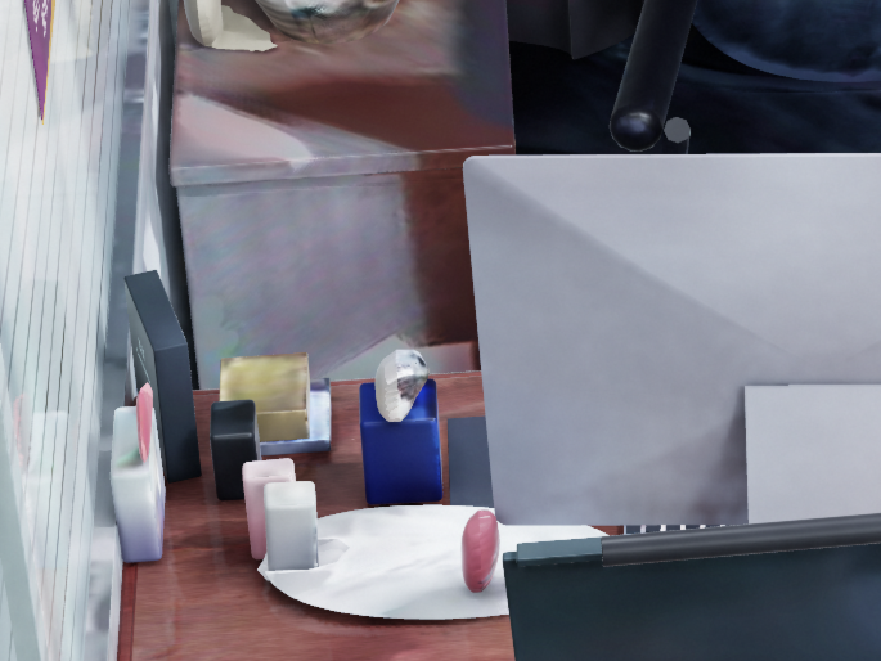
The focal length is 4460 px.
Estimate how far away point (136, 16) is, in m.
5.206
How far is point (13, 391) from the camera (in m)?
3.824
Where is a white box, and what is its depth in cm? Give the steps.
Location: (286, 512)
Edges: (289, 482), (293, 569)
Apparent size = sqrt((293 - 289)^2 + (569 - 482)^2) = 87 px
True size ≈ 9.0 cm
Depth = focal length * true size / apparent size = 4460 * 9.0 / 87 = 461.4 cm
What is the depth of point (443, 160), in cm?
529.3
